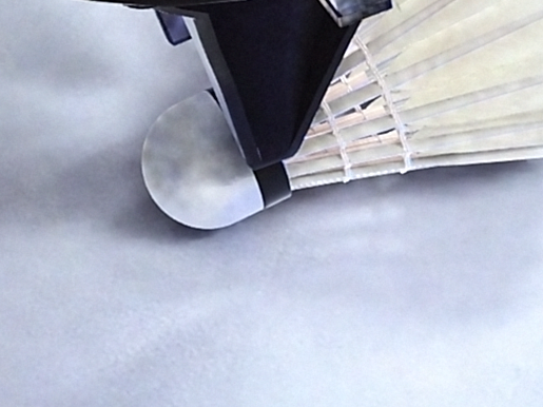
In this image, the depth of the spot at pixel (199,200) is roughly fifty-six centimetres.
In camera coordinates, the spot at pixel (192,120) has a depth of fifty-six centimetres.
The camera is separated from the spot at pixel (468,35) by fifty-five centimetres.
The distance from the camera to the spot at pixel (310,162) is fifty-six centimetres.
